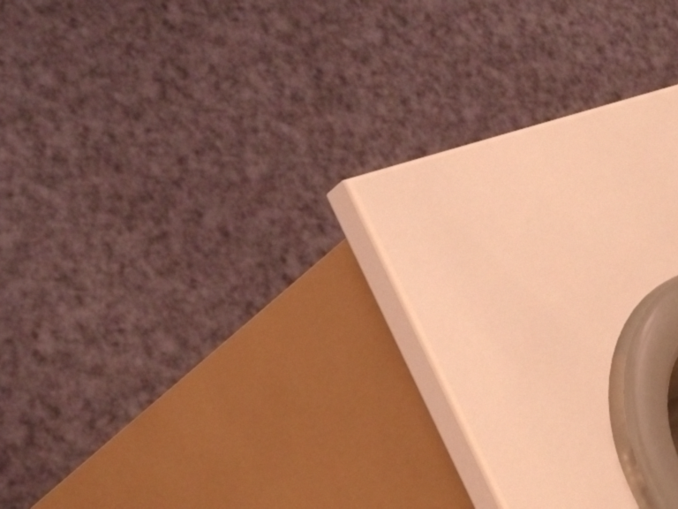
Input: Which is nearest the camera out of point column 455, row 360 and point column 52, row 293?
Output: That would be point column 455, row 360.
Input: What depth would a depth sensor at the camera report for point column 195, row 11?
Output: 137 cm.
Input: Answer this for the image: point column 670, row 47 closer to the camera than point column 159, row 114? Return a boolean.
Output: False
Input: Say which is nearer to the lens: point column 236, row 275 or point column 320, row 328.
Output: Point column 320, row 328 is the nearer one.
Input: Can you measure point column 320, row 328 to point column 670, row 47?
Output: Somewhere around 99 cm.
Input: I want to know how far point column 236, row 275 is from point column 159, row 114.
Output: Around 10 cm, point to point.
